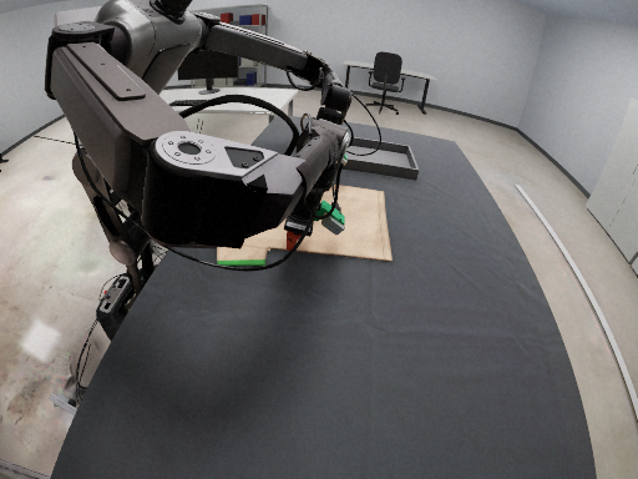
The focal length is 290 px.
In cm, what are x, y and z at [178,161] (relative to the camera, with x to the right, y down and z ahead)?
(-10.0, -5.6, 18.8)

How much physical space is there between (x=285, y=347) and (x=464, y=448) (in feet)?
1.075

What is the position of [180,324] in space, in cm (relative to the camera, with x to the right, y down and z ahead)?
(-24.2, 14.9, 45.8)

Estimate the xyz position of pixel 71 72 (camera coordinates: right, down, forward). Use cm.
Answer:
(-28.1, -18.9, 21.0)

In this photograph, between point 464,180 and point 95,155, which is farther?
point 464,180

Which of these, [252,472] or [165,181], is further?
[252,472]

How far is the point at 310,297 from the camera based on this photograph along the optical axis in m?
0.532

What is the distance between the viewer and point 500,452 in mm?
307

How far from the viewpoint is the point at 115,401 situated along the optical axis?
13.02 inches

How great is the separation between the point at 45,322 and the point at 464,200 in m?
2.360

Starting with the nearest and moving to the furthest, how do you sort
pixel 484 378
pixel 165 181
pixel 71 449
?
pixel 165 181, pixel 71 449, pixel 484 378

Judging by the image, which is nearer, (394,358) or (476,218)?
(394,358)

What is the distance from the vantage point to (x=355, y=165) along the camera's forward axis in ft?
2.998

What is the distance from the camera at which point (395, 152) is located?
107.1 cm

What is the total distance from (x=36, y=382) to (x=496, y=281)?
2.158 m

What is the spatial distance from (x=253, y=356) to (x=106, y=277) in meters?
1.785

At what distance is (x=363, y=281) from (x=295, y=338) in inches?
7.24

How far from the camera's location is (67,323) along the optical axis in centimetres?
129.6

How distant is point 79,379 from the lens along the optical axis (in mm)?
1065

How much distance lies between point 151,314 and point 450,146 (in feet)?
4.347

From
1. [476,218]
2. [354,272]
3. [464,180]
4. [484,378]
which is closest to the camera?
[484,378]

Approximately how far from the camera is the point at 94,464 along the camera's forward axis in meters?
0.244

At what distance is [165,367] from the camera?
1.291 feet
